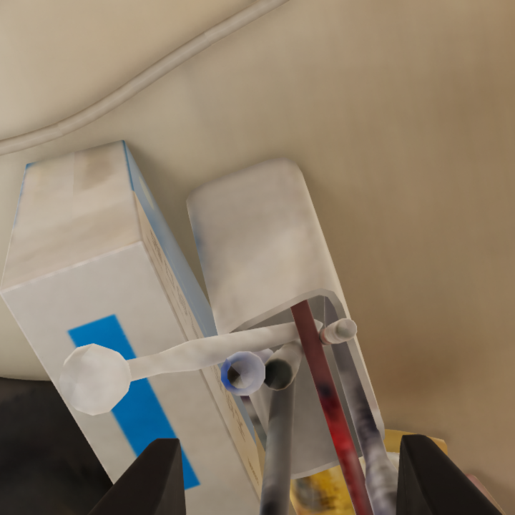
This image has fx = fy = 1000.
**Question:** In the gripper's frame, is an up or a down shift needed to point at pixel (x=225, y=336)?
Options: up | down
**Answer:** down

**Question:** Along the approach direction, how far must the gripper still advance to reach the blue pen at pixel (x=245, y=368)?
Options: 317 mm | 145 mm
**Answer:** 145 mm

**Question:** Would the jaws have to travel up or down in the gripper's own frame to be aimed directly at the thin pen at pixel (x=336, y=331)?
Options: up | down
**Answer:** down

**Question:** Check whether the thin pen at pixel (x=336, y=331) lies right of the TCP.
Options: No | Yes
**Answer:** Yes

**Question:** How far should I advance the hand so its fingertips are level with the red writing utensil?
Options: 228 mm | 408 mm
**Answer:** 228 mm

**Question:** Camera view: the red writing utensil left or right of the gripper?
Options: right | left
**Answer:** right

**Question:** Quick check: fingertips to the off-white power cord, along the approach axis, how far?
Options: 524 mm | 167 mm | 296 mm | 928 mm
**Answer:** 296 mm

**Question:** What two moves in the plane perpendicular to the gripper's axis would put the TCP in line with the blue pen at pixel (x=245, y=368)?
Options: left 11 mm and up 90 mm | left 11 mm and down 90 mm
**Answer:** left 11 mm and down 90 mm

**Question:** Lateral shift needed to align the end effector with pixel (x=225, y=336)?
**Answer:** Left 19 mm.

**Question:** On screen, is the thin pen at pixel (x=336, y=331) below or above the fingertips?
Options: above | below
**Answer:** above

